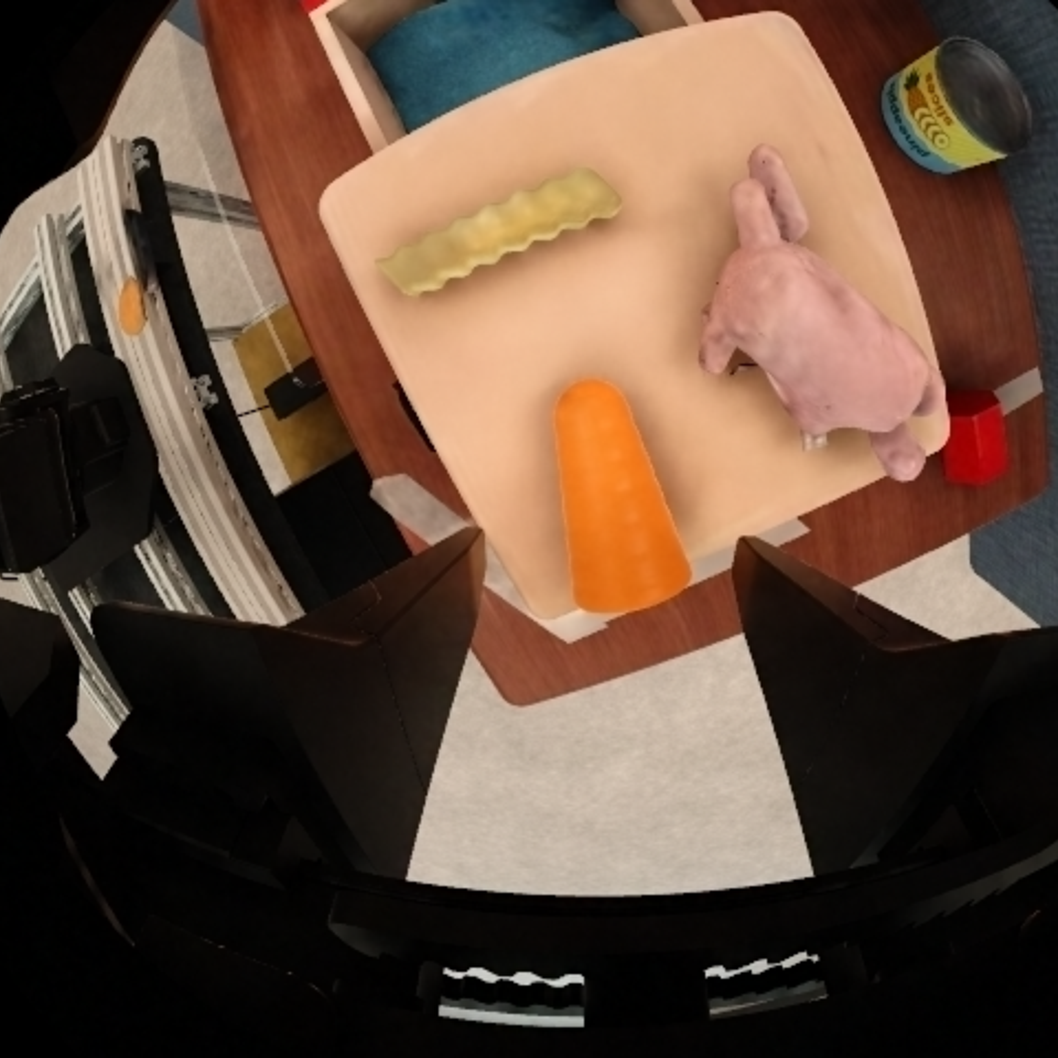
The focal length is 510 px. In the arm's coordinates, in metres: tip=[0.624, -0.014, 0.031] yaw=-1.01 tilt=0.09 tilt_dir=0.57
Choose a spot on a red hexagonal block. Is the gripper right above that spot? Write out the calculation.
Red hexagonal block: at (973, 411)
Where the gripper would land: (610, 542)
Error right in the picture: about 0.186 m
Error up in the picture: about 0.034 m
Picture right, in the arm's axes = (cos(yaw), sin(yaw)) = (cos(-1.01), sin(-1.01)) = (0.532, -0.847)
Picture up, in the arm's axes = (-sin(yaw), cos(yaw)) = (0.847, 0.532)
Move = error right * picture right + error up * picture up = 0.186 * (0.532, -0.847) + 0.034 * (0.847, 0.532) = (0.128, -0.139) m
Goal = tip + move = (0.624, -0.014) + (0.128, -0.139) = (0.752, -0.153) m
Distance to move = sqrt(0.128^2 + (-0.139)^2) = 0.189 m
Lined up (within 0.02 m)? 0.189 >= 0.02, so no
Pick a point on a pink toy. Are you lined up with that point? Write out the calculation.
Pink toy: at (785, 316)
Where the gripper would land: (610, 542)
Error right in the picture: about 0.036 m
Error up in the picture: about 0.055 m
Picture right, in the arm's axes = (cos(yaw), sin(yaw)) = (cos(-1.01), sin(-1.01)) = (0.532, -0.847)
Picture up, in the arm's axes = (-sin(yaw), cos(yaw)) = (0.847, 0.532)
Move = error right * picture right + error up * picture up = 0.036 * (0.532, -0.847) + 0.055 * (0.847, 0.532) = (0.066, -0.001) m
Goal = tip + move = (0.624, -0.014) + (0.066, -0.001) = (0.690, -0.015) m
Distance to move = sqrt(0.066^2 + (-0.001)^2) = 0.066 m
Lined up (within 0.02 m)? 0.066 >= 0.02, so no
